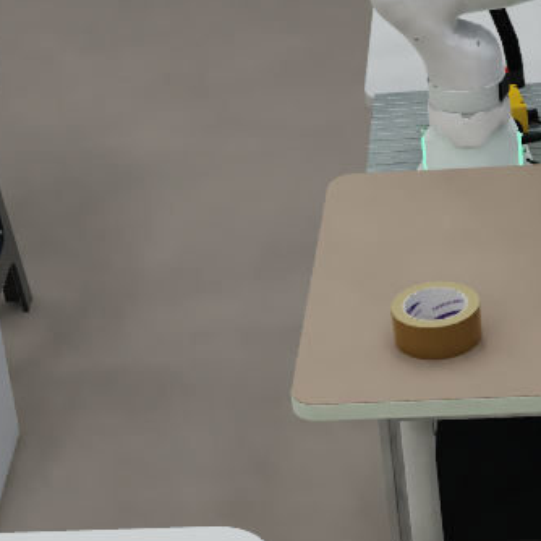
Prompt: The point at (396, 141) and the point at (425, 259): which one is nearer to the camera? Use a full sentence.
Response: Of the point at (396, 141) and the point at (425, 259), nearest the camera position is the point at (425, 259).

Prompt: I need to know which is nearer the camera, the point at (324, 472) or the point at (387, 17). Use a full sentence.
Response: From the camera's viewpoint, the closer of the point at (324, 472) and the point at (387, 17) is the point at (387, 17).

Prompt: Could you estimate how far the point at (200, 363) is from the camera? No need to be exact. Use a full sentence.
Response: The point at (200, 363) has a depth from the camera of 519 centimetres.

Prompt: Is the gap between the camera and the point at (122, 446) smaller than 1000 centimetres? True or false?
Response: True.

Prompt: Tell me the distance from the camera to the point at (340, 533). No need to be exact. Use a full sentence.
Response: The range from the camera to the point at (340, 533) is 465 centimetres.

